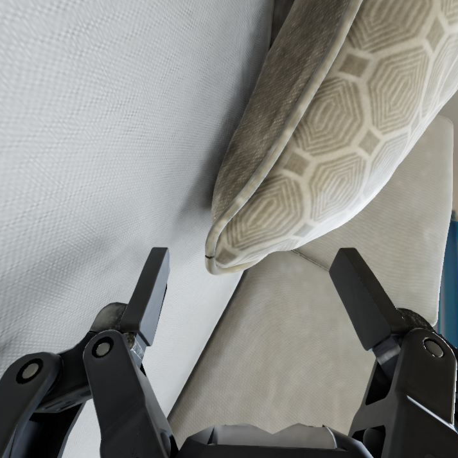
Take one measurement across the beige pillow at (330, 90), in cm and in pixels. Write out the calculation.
True size ≈ 12.9 cm
Opposite edges: (269, 50), (413, 145)
Apparent size = √((413 − 269)² + (145 − 50)²) = 173 px
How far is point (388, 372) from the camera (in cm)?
7.2
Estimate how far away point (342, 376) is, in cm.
37.7
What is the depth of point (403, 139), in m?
0.134
